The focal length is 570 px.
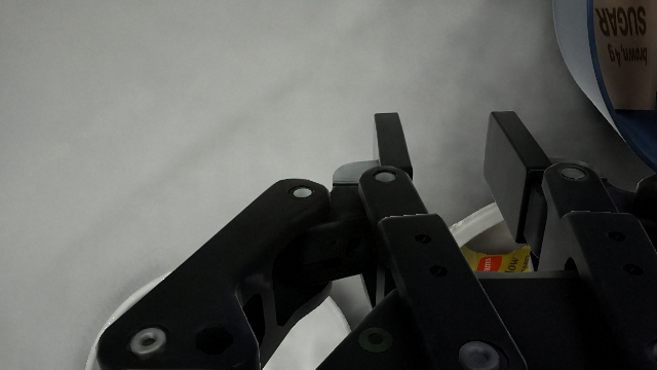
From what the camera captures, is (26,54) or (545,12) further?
(545,12)

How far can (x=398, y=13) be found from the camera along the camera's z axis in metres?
0.249

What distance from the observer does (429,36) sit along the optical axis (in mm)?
255

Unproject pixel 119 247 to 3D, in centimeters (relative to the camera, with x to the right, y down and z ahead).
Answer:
(-9.1, 2.7, 24.7)

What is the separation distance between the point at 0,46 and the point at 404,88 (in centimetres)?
16.6

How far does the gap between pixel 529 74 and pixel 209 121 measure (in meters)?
0.151

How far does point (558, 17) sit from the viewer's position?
9.58 inches

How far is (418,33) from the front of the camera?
0.830 ft

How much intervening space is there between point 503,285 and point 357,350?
2.9 cm

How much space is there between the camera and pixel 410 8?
24.9 cm

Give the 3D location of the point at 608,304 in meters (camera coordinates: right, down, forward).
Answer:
(0.041, 0.017, 0.083)

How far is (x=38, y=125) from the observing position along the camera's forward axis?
0.748 feet

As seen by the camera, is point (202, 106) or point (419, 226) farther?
point (202, 106)

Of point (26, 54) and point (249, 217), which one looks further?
point (26, 54)

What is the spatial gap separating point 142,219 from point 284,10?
0.356ft

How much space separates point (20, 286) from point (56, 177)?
0.167 feet

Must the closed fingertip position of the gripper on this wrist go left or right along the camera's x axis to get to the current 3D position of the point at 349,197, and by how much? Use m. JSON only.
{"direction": "left", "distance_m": 0.029}

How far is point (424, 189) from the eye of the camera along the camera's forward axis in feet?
0.896

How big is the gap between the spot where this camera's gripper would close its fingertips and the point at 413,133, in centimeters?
9.5

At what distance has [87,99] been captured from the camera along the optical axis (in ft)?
0.753

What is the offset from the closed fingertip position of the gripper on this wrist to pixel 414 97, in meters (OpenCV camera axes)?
(0.006, -0.028, 0.090)

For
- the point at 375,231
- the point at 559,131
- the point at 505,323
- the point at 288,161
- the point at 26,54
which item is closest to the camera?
the point at 505,323

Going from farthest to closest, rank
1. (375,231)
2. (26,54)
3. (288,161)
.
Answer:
1. (288,161)
2. (26,54)
3. (375,231)

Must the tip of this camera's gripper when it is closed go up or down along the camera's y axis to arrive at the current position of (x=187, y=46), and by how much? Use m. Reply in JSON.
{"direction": "up", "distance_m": 0.044}

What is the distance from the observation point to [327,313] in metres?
0.260

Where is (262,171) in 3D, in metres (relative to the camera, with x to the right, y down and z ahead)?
(-0.030, -0.006, 0.253)

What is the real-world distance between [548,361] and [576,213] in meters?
0.032
